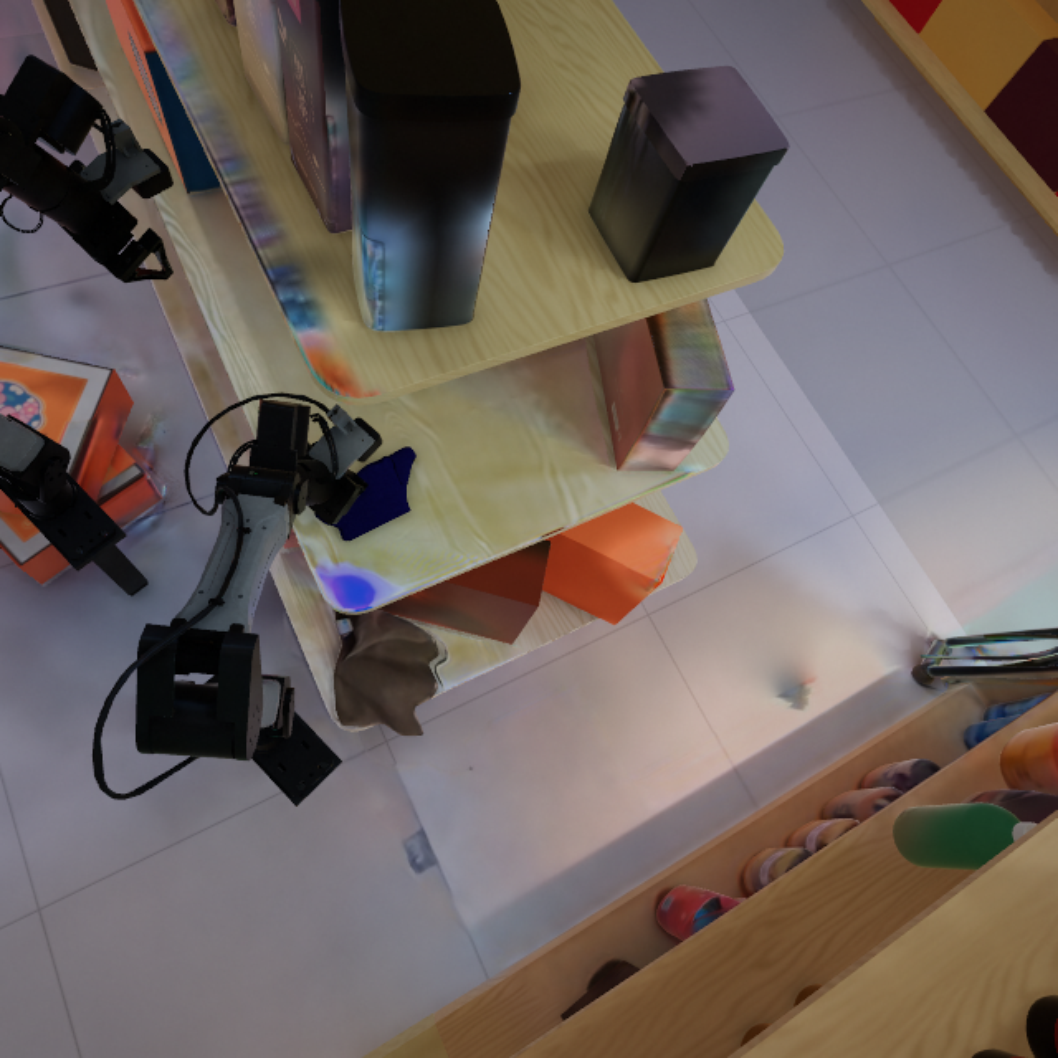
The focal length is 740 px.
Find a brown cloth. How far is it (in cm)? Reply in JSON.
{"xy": [371, 683], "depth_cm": 129.1}
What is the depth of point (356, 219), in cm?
64.8
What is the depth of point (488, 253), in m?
0.808
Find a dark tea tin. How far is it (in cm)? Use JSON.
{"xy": [435, 266], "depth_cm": 67.2}
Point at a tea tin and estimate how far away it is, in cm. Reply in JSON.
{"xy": [627, 204], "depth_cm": 78.0}
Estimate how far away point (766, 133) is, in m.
0.712
